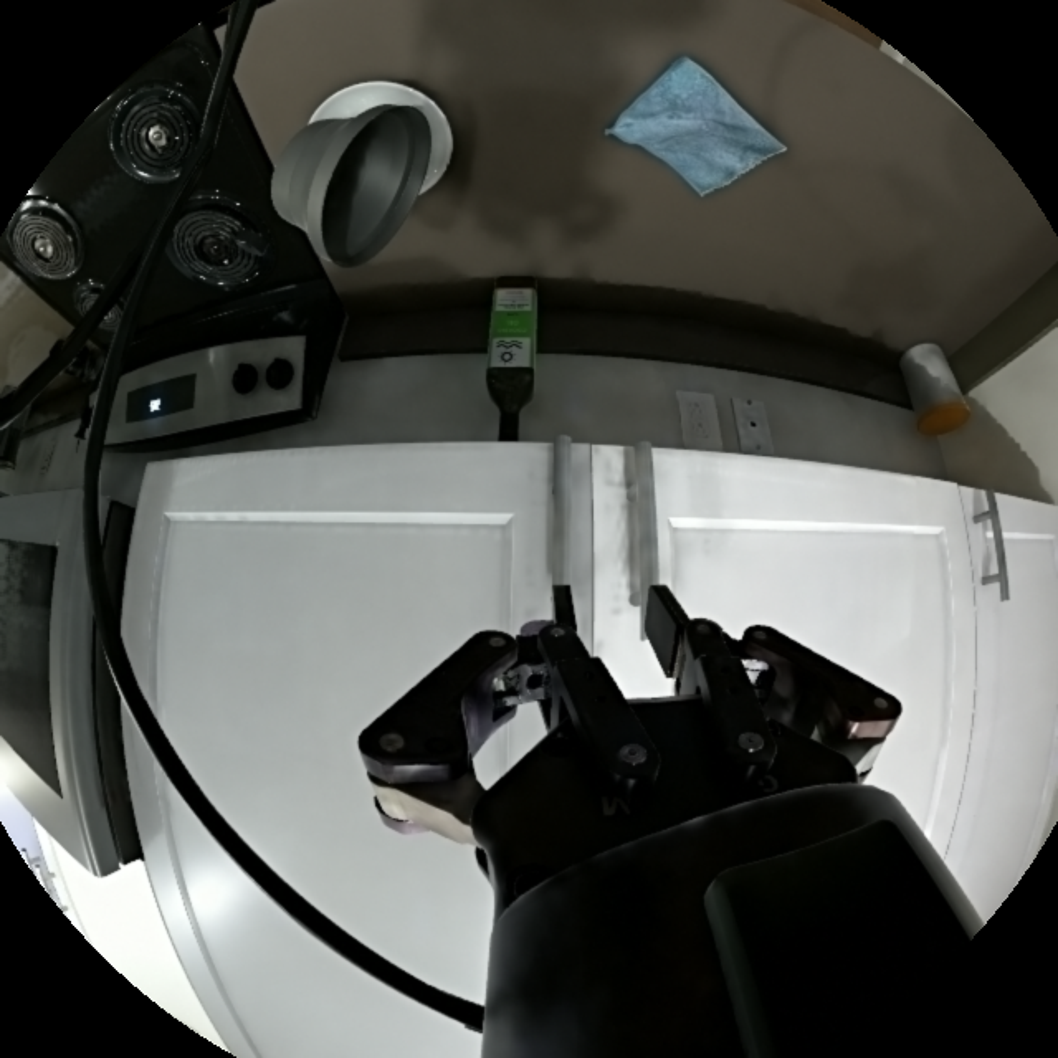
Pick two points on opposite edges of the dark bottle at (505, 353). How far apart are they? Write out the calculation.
Actual span: about 7.2 cm
Edges: (487, 353), (535, 354)
Span in pixels = sqrt((535 - 487)^2 + (354 - 353)^2) = 48 px
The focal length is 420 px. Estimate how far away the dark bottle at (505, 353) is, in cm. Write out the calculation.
Distance = focal length * actual span / span in pixels = 420 * 7.2 / 48 = 63.0 cm
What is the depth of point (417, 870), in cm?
23.1
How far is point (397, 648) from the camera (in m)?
0.273
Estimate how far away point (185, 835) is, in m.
0.223
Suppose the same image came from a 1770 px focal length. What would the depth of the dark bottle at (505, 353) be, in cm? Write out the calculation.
Distance = focal length * actual span / span in pixels = 1770 * 7.2 / 48 = 265.5 cm
